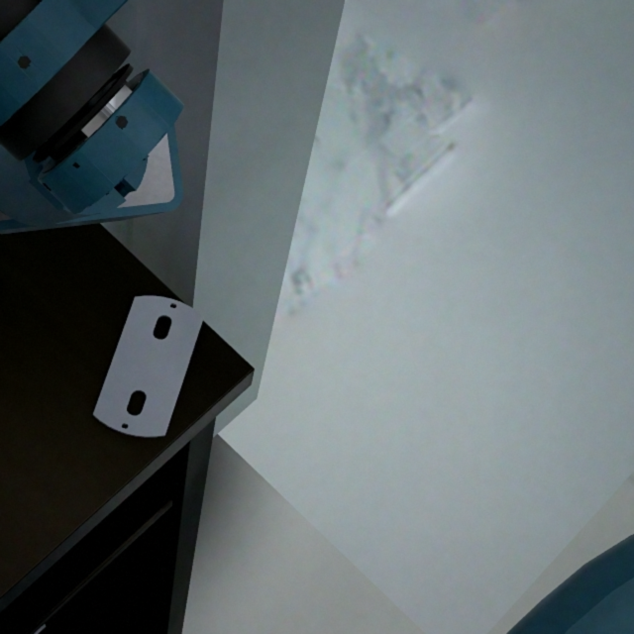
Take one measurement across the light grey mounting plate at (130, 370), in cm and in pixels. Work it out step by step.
Real span ≈ 4.3 cm
Opposite edges: (114, 355), (184, 378)
Apparent span = √((184 − 114)² + (378 − 355)²) = 74 px
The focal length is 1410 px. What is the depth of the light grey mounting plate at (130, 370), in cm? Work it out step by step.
Distance from the camera = focal length × real span / apparent span = 1410 × 4.3 / 74 = 81.9 cm
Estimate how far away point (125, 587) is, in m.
1.464
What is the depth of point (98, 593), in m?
1.217
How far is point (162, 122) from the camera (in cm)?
48.2
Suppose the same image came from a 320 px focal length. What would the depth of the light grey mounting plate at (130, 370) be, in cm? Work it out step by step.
Distance from the camera = focal length × real span / apparent span = 320 × 4.3 / 74 = 18.6 cm
